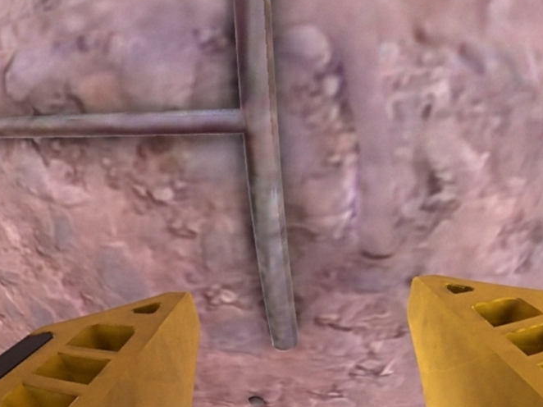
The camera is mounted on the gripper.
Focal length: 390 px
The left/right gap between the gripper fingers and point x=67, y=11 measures eight centimetres left.
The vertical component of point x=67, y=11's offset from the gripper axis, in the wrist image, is seven centimetres up.
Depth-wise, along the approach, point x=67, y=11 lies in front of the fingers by five centimetres.
